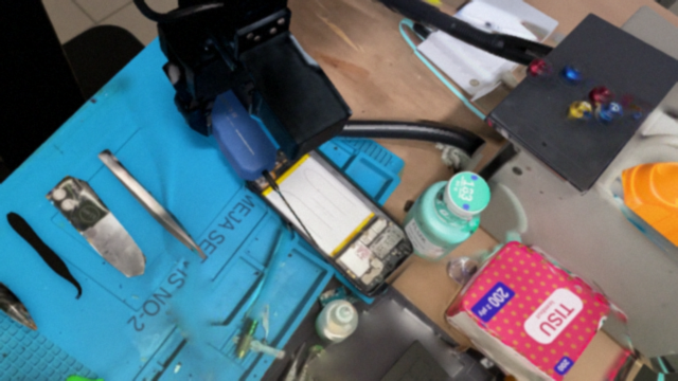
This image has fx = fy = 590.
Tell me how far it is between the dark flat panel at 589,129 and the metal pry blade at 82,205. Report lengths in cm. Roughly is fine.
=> 45
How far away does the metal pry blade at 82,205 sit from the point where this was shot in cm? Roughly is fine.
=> 55
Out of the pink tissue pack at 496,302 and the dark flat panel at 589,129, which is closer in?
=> dark flat panel
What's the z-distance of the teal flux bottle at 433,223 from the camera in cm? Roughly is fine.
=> 52
